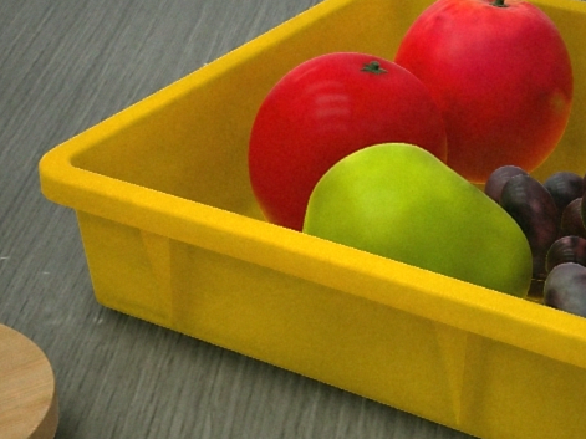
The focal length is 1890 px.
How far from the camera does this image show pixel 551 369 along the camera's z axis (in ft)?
1.967

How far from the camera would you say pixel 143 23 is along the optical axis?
3.262 ft

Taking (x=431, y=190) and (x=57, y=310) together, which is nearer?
(x=431, y=190)

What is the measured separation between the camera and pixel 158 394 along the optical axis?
2.216 ft

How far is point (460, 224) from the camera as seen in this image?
2.167 feet

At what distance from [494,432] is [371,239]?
79 mm

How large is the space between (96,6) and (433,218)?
1.348 feet

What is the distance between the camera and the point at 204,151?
768 millimetres

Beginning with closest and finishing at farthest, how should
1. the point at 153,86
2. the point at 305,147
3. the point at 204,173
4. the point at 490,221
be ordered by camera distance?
1. the point at 490,221
2. the point at 305,147
3. the point at 204,173
4. the point at 153,86

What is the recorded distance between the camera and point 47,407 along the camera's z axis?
0.621 metres

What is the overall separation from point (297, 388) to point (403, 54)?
0.178 metres

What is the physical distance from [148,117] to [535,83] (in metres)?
0.158

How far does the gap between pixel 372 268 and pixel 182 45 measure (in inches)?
14.65

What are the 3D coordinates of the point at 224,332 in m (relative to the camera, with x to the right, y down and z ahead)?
(-0.025, 0.041, 0.690)

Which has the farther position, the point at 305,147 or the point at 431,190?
the point at 305,147

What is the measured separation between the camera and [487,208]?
0.673m

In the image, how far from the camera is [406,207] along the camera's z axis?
0.653m

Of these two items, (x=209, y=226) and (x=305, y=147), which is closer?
(x=209, y=226)

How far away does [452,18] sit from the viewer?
30.50 inches

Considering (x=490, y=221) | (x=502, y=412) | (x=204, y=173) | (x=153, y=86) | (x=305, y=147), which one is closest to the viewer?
(x=502, y=412)

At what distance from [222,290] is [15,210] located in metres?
0.162

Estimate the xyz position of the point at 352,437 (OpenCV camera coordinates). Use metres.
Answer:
(0.020, 0.074, 0.645)

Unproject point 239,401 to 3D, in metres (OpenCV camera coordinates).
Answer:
(-0.019, 0.064, 0.669)
